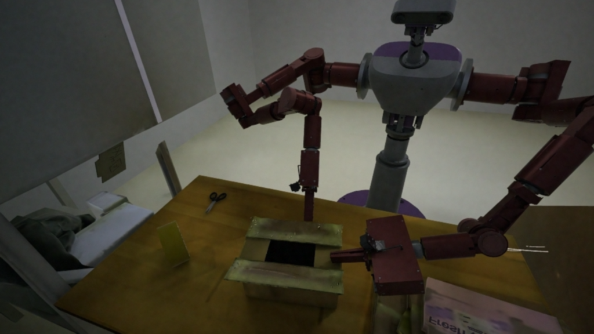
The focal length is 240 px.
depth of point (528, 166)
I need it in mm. Around 470 mm.
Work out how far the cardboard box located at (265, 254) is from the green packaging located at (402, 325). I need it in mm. Around 339 mm.
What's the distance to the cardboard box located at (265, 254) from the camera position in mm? Around 568 mm.
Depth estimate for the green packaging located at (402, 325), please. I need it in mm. Around 536 mm.
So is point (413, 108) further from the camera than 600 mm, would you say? Yes.
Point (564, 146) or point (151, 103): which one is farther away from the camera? Point (151, 103).
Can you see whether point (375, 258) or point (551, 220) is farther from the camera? Point (551, 220).
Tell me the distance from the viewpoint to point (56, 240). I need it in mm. Around 766 mm.
